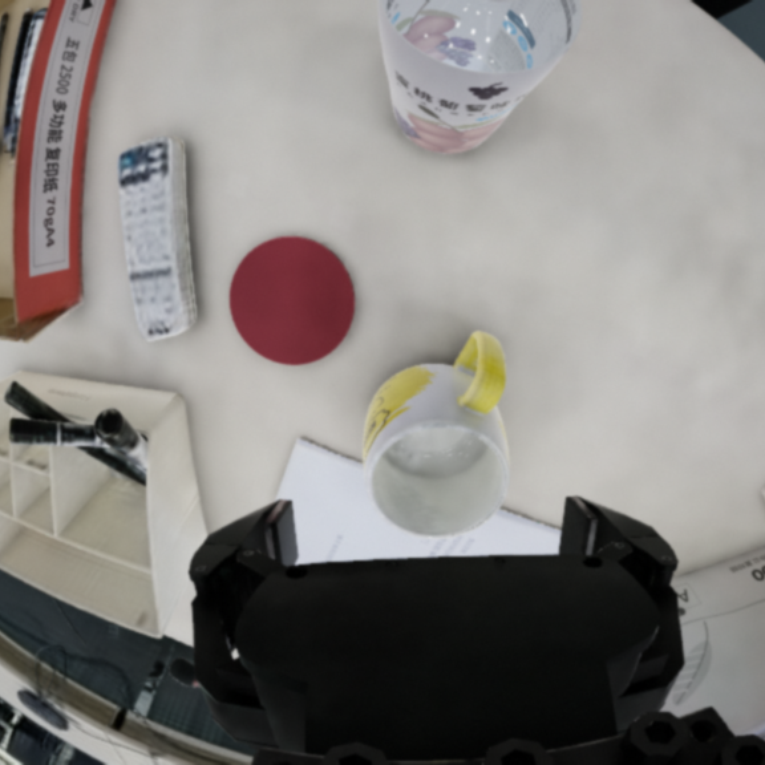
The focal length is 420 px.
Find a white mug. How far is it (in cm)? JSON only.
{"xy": [464, 473], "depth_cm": 30.4}
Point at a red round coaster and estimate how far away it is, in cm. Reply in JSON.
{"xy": [271, 287], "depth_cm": 27.1}
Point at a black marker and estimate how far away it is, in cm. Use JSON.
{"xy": [13, 392], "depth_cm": 19.9}
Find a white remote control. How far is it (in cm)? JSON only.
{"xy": [162, 316], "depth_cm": 25.5}
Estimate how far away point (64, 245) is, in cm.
23.6
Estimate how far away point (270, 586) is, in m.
0.08
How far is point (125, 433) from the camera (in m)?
0.22
